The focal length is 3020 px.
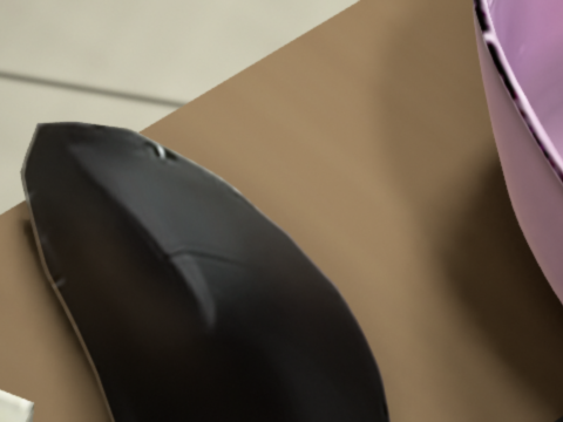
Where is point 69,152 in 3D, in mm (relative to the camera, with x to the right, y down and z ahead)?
(-51, -14, 720)

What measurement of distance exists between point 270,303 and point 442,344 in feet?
0.250

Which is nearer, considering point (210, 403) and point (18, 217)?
point (210, 403)

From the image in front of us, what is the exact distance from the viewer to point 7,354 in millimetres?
733

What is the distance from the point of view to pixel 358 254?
2.492ft

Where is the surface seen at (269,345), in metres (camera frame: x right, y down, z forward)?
(-0.003, 0.031, 0.686)

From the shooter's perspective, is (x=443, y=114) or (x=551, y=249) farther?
(x=443, y=114)

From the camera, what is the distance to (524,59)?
0.770m

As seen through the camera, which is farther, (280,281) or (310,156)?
(310,156)

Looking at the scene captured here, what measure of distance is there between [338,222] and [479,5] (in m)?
0.081

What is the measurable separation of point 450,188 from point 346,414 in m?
0.090

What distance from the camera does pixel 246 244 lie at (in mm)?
699

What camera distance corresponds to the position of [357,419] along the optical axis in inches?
27.89

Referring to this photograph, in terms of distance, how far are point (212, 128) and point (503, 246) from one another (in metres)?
0.080

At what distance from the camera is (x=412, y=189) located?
0.771m

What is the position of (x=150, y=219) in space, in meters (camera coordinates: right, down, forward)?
(-0.030, 0.002, 0.690)

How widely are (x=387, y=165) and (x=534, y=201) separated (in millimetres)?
61

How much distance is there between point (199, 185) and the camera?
710 mm

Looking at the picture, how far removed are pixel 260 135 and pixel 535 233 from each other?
0.261ft

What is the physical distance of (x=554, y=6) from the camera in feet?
2.523

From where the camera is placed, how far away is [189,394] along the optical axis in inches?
27.74
